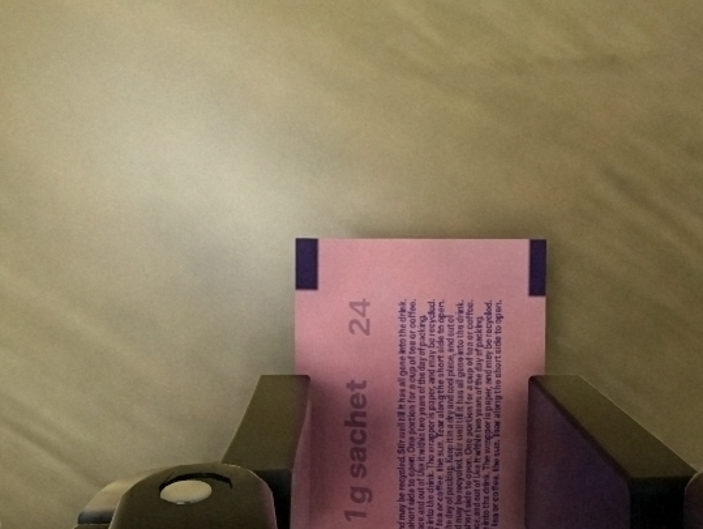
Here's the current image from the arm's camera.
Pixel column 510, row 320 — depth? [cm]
9.5 cm
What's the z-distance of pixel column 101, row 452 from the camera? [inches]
5.5 in
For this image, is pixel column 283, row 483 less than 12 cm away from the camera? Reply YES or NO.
YES
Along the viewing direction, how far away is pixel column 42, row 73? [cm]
13.1 cm
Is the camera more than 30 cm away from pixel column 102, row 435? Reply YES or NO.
NO
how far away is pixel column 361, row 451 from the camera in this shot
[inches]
3.8 in
